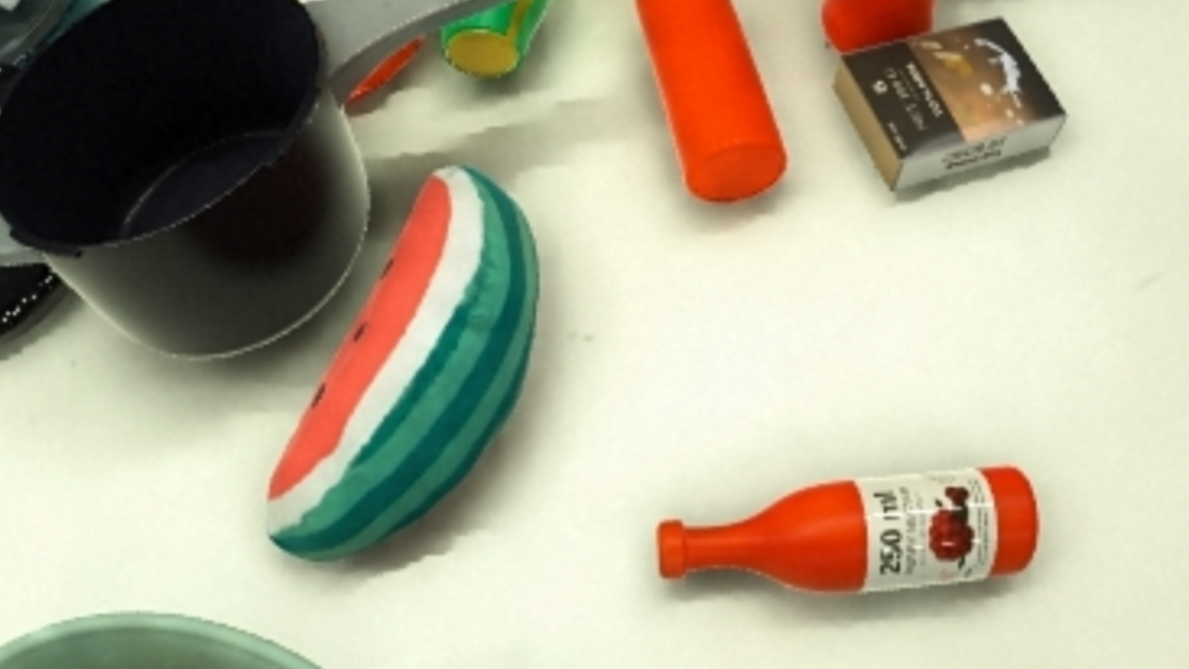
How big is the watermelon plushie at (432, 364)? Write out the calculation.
Actual span ≈ 12.2 cm
Endpoints: (329, 561), (518, 204)
Apparent span = sqrt((518 - 329)^2 + (561 - 204)^2) = 404 px
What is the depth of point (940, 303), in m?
0.305
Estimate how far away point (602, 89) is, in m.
0.362
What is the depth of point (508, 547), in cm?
29.4
